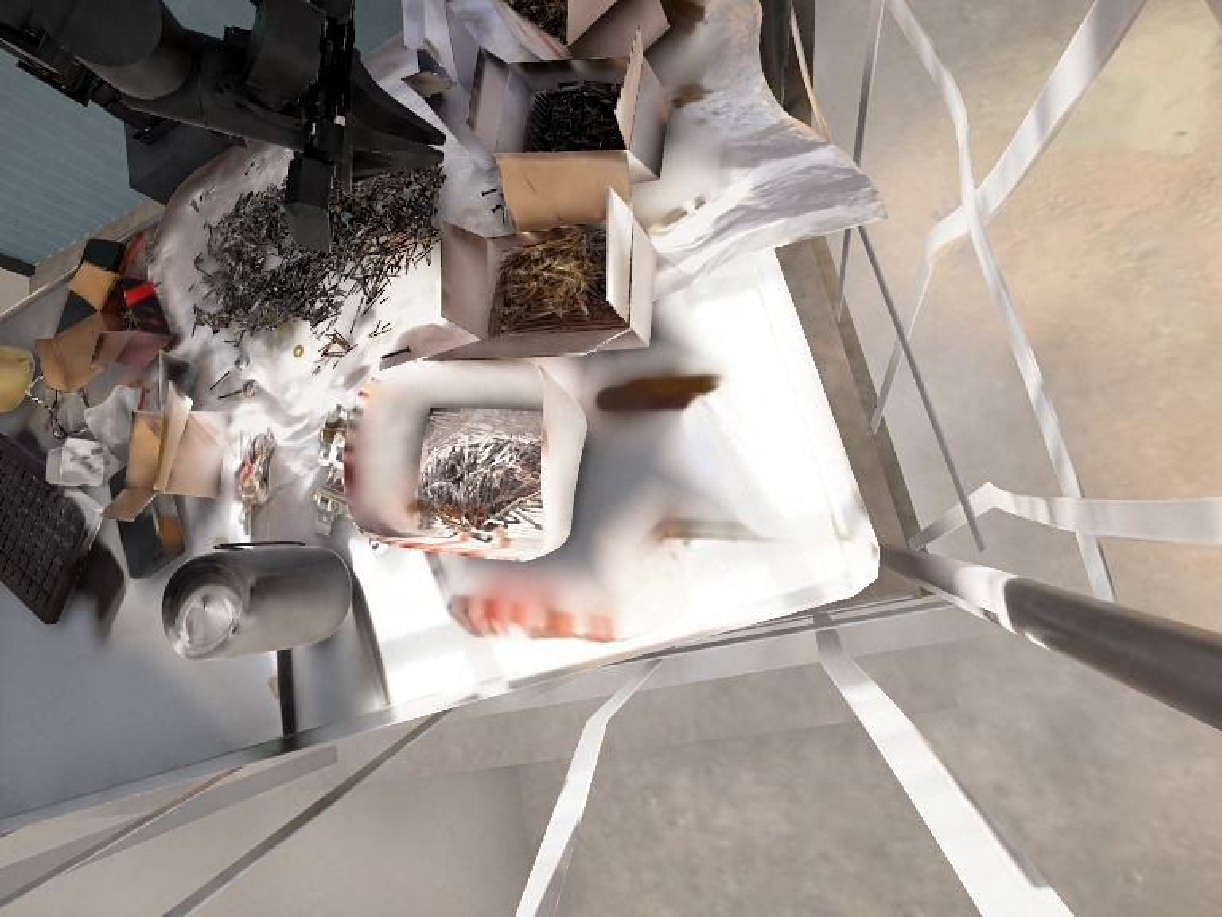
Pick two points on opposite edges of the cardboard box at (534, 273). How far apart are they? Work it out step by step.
True span ≈ 15.7 cm
Endpoints: (440, 278), (655, 268)
Span in the image = √((655 − 440)² + (278 − 268)²) = 215 px
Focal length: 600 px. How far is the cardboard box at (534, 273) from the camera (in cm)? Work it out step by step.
Depth = focal length × true span ÷ span in the image = 600 × 15.7 ÷ 215 = 43.8 cm
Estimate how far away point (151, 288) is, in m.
0.686
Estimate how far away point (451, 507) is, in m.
0.496
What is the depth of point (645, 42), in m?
0.498
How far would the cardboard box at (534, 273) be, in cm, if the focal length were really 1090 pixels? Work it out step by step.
Depth = focal length × true span ÷ span in the image = 1090 × 15.7 ÷ 215 = 79.6 cm
